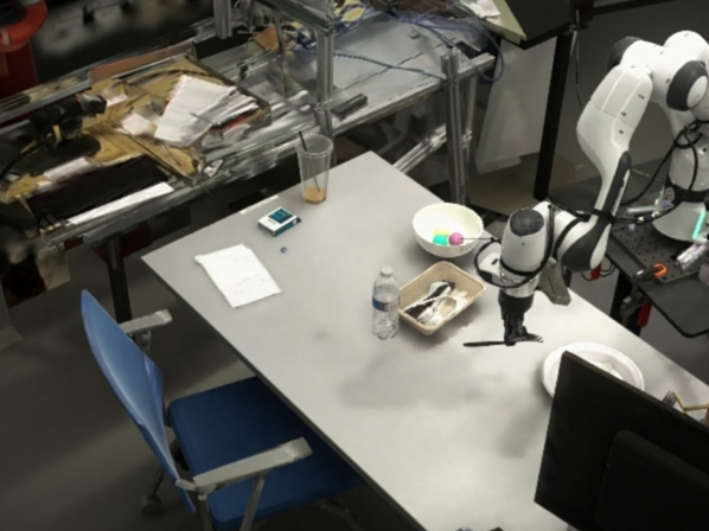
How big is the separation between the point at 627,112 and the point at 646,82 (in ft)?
0.23

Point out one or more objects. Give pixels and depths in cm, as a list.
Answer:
- chair (249,448): 276.7 cm
- beige cutlery box (460,277): 276.0 cm
- white folded paper (246,268): 281.7 cm
- plastic cup (310,170): 294.7 cm
- clear plastic water bottle (384,296): 253.7 cm

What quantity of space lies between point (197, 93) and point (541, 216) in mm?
1369

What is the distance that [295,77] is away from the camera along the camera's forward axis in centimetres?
353.5

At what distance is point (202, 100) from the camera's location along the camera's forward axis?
3236 mm

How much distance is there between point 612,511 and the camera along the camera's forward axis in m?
1.91

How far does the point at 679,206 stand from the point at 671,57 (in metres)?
0.54

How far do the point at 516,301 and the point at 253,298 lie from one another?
2.284ft

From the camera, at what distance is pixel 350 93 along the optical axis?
11.405 ft

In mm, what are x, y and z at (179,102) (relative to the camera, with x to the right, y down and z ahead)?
(-502, -468, 3224)

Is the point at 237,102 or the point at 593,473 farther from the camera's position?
the point at 237,102

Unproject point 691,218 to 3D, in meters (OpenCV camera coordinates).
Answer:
(0.819, -0.114, 2.739)

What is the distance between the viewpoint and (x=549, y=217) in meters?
2.28

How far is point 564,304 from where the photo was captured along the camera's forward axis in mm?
2351

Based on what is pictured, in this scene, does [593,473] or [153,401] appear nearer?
[593,473]

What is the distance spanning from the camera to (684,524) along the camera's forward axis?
1.81 m

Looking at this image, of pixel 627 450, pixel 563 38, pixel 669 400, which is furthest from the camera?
pixel 563 38

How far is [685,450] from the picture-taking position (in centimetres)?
178.3
